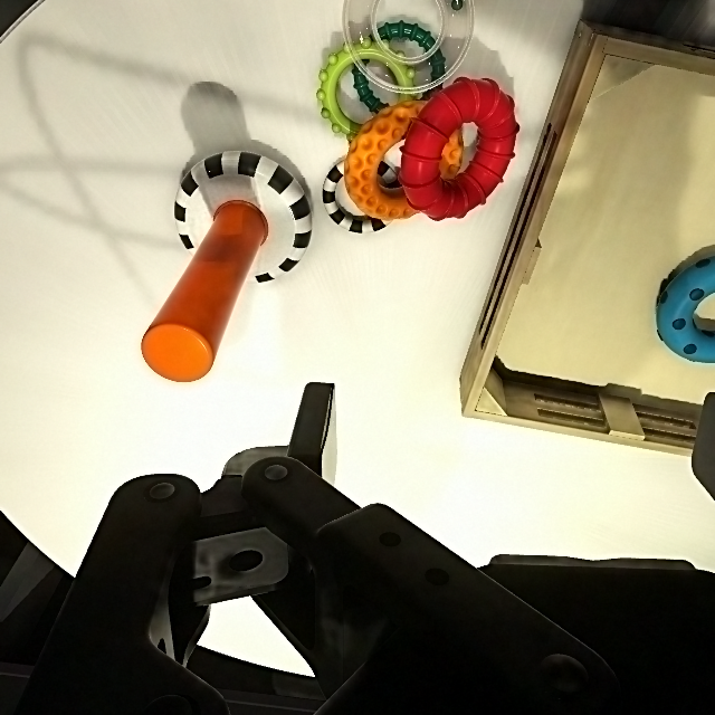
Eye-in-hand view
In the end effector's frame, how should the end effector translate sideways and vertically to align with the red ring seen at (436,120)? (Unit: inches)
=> left: 0.2 in and up: 2.0 in
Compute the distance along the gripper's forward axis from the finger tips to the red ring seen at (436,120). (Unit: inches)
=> 11.1 in
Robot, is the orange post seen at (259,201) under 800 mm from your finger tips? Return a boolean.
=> true
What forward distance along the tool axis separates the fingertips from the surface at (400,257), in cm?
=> 37.4 cm
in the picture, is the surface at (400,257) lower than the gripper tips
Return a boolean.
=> false
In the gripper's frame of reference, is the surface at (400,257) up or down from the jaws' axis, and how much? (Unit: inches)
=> down: 2.3 in
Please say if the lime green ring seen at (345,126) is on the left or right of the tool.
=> left
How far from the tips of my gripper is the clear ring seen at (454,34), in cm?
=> 32.1 cm
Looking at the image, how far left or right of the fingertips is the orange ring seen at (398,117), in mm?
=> left: 27 mm
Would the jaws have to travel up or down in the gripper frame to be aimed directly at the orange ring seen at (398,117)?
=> up
